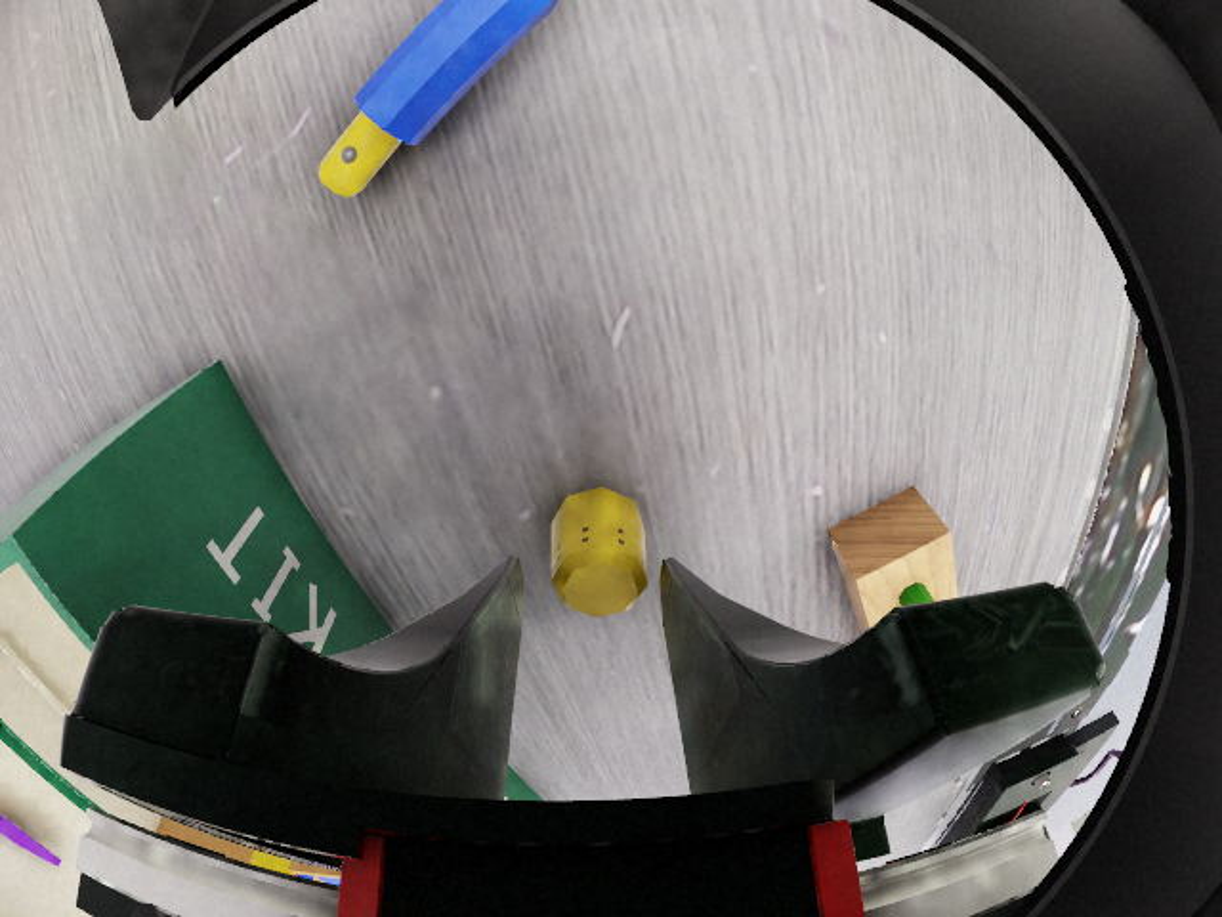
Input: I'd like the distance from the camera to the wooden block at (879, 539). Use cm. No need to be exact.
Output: 15 centimetres.
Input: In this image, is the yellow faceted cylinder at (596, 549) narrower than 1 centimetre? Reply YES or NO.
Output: NO.
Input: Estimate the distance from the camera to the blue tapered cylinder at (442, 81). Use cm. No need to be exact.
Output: 9 centimetres.
